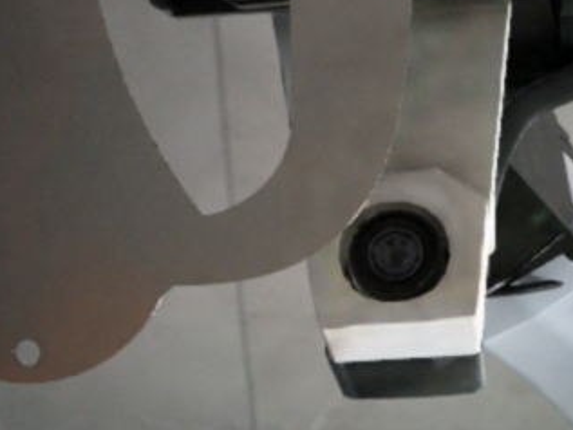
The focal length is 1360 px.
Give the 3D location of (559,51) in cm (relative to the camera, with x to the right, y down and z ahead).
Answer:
(7.6, -4.6, 37.8)

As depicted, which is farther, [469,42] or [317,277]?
[469,42]

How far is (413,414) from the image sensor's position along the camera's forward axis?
895 millimetres

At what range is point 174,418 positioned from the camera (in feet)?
2.986

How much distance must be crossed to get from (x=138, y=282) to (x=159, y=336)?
0.682 m

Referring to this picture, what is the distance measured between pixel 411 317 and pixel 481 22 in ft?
0.249

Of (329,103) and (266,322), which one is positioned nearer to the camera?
(329,103)

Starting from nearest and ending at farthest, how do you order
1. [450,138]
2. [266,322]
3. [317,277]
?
[317,277] < [450,138] < [266,322]

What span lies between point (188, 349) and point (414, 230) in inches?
25.39

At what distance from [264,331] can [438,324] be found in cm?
63.9

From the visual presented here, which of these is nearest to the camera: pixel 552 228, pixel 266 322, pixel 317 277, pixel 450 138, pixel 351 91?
pixel 351 91

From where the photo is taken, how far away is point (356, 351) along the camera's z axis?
257mm

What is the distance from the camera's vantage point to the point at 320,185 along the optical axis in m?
0.207

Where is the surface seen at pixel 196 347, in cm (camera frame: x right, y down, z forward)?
(-5.8, 8.6, 88.8)

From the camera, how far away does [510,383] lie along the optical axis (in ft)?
2.889

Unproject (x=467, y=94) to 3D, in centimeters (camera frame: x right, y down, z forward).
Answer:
(3.7, -2.5, 27.8)

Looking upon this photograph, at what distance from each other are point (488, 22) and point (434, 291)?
7.0 centimetres

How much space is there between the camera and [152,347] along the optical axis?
2.921 ft

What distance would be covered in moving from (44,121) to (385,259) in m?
0.072

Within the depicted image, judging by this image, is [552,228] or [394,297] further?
[552,228]

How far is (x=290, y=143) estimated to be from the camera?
0.208m

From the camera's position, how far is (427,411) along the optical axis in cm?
89.3

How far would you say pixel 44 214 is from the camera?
0.700ft
